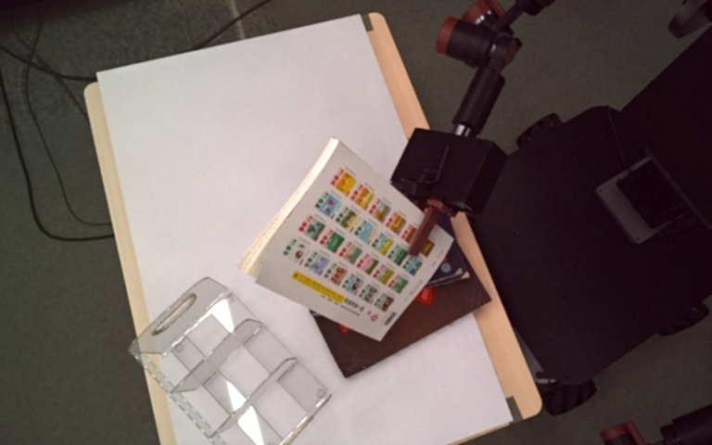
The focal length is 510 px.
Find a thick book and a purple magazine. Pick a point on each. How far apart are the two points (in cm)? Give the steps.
Thick book: pixel (332, 234), depth ≈ 60.4 cm
Purple magazine: pixel (466, 273), depth ≈ 83.1 cm
Difference across the image ≈ 22.1 cm
Depth difference = 83.1 - 60.4 = 22.7 cm
Total distance = √(difference across the image² + depth difference²) = √(22.1² + 22.7²) = 31.7 cm
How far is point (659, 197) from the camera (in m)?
1.21
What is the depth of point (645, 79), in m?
1.76
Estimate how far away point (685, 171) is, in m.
0.75
